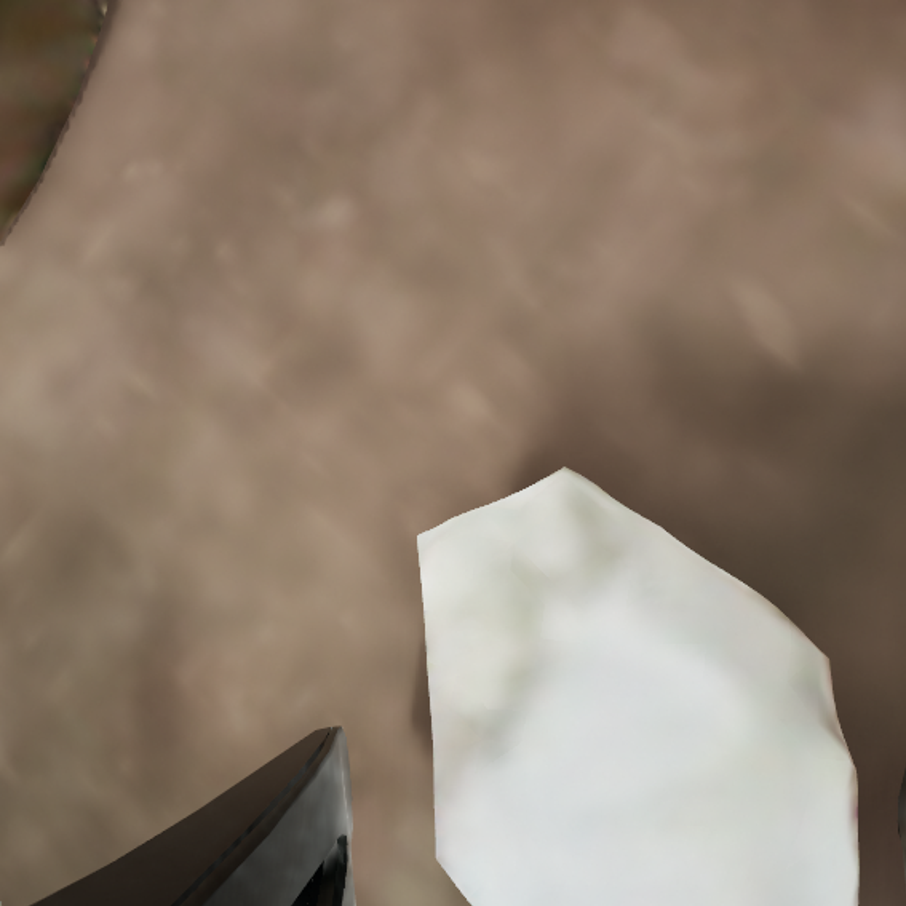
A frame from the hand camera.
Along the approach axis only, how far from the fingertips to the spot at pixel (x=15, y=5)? 2.1 inches.
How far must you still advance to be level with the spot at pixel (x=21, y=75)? 2.1 inches.
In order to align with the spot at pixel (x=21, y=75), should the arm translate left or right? Left.
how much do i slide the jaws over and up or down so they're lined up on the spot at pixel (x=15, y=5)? Left by 3.2 inches / up by 3.5 inches.
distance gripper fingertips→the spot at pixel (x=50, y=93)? 5.0 inches.
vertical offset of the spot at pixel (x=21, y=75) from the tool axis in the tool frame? Up by 3.1 inches.
